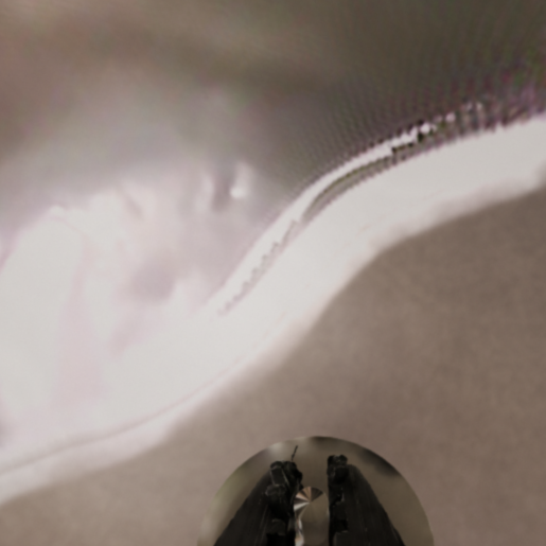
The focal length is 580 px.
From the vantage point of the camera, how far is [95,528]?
207 millimetres

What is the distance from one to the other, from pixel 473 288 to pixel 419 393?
44 mm

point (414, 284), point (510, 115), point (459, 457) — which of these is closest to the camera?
point (510, 115)

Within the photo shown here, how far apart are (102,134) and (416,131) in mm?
109

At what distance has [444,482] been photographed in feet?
0.593

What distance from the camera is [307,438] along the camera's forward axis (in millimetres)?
113

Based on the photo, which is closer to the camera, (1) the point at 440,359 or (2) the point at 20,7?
(2) the point at 20,7

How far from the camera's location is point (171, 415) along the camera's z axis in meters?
0.218

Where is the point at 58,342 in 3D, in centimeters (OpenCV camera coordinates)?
(-7.8, 2.6, 22.0)

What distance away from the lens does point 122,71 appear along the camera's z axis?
19.5 centimetres

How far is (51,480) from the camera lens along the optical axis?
0.687 ft

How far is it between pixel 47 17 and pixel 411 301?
145 mm

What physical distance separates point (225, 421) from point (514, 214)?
12.6 centimetres

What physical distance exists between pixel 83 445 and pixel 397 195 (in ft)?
0.470

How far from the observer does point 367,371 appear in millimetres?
217

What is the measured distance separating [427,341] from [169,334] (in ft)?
0.313

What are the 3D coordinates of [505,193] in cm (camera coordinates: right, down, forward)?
(6.7, -2.3, 16.3)

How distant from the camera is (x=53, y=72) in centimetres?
18.9

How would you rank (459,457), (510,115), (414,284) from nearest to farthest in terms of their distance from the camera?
(510,115) < (459,457) < (414,284)

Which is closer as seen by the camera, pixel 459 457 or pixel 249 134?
pixel 459 457

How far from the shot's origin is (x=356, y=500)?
7.6 cm

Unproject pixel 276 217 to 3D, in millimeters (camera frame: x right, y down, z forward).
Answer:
(2, -21, 226)
